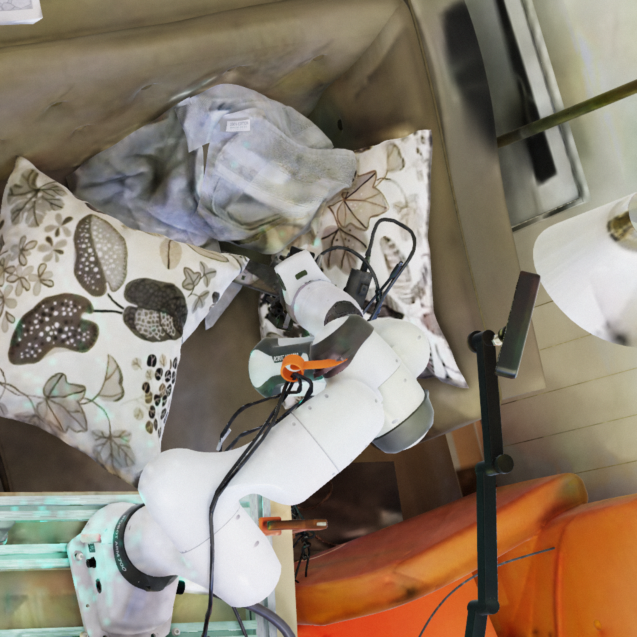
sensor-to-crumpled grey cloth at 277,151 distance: 3.93m
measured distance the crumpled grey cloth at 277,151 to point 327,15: 0.25m
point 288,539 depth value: 3.67m
